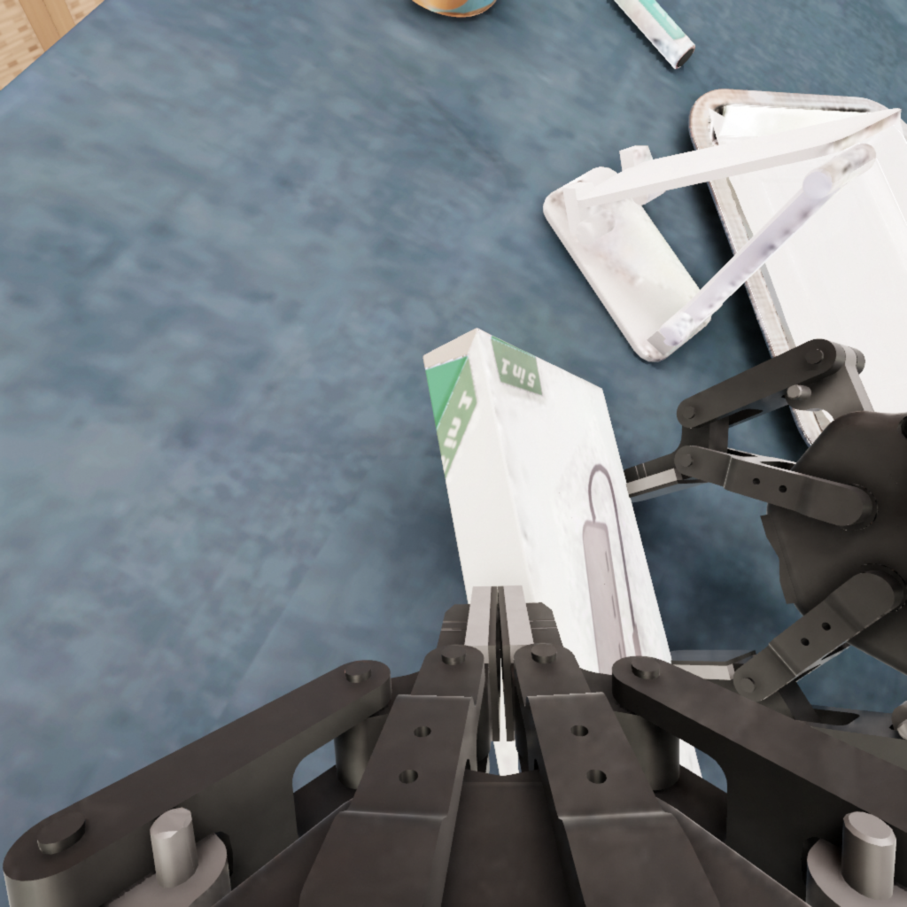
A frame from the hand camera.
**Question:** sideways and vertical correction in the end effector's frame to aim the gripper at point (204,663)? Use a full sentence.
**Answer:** The sideways and vertical offset from the gripper's axis to point (204,663) is 109 millimeters left and 39 millimeters down.

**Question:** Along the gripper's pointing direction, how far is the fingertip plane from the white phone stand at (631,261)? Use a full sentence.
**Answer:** The forward offset of the white phone stand at (631,261) from the gripper's fingertips along the approach axis is 179 millimeters.

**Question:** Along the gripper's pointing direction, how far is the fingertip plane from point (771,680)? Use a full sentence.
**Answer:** The forward offset of point (771,680) from the gripper's fingertips along the approach axis is 47 millimeters.

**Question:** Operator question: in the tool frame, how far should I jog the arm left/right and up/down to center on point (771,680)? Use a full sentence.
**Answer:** The in-plane displacement from the gripper axis to point (771,680) amounts to 96 millimeters right and 38 millimeters down.

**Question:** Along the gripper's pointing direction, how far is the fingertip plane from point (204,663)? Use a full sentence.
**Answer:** The forward offset of point (204,663) from the gripper's fingertips along the approach axis is 46 millimeters.

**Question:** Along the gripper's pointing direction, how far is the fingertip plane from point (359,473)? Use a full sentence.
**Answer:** The forward offset of point (359,473) from the gripper's fingertips along the approach axis is 92 millimeters.

